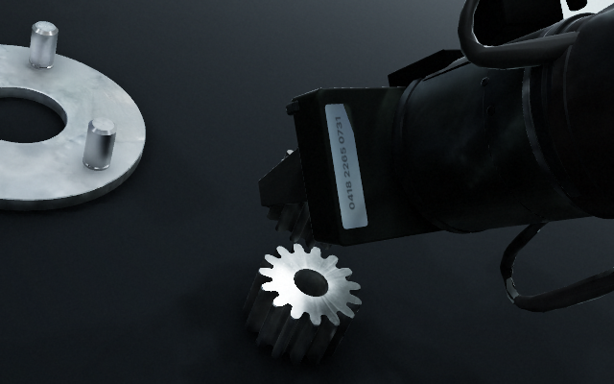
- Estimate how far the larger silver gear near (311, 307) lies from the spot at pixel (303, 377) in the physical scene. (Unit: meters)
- Close to 0.034 metres.
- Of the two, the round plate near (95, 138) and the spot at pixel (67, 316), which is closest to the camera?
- That's the spot at pixel (67, 316).
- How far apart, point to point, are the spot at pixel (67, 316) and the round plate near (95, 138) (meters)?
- Somewhere around 0.096 metres.
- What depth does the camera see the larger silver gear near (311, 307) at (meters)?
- I'd say 0.328 metres.
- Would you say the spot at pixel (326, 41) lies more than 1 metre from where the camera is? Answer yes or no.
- no
